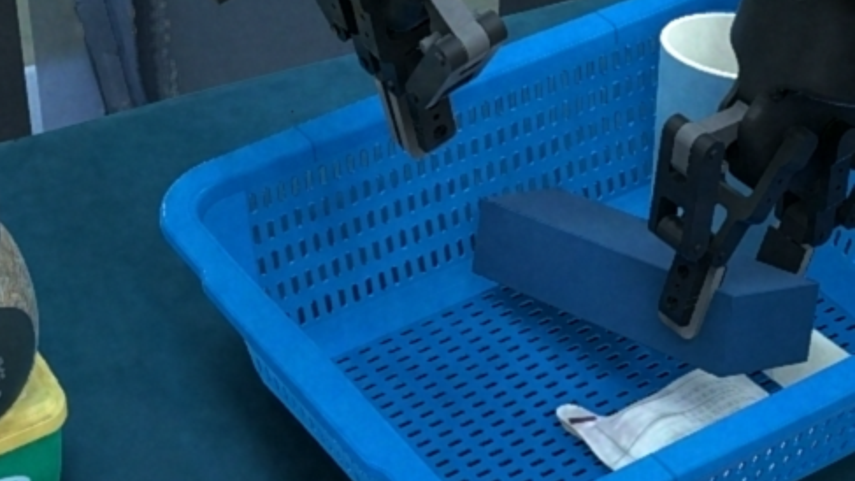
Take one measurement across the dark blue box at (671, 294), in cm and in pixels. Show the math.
Actual size: about 17.0 cm
Endpoints: (477, 224), (810, 344)
Size in the image = sqrt((810 - 477)^2 + (344 - 224)^2) = 354 px
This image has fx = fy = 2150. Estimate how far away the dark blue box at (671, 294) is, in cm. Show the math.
Depth = focal length * actual size / size in the image = 2150 * 17.0 / 354 = 103.2 cm
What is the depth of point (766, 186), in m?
0.883
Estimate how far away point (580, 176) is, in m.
1.071
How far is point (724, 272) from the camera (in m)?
0.908
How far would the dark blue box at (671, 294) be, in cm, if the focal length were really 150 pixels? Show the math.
Depth = focal length * actual size / size in the image = 150 * 17.0 / 354 = 7.2 cm
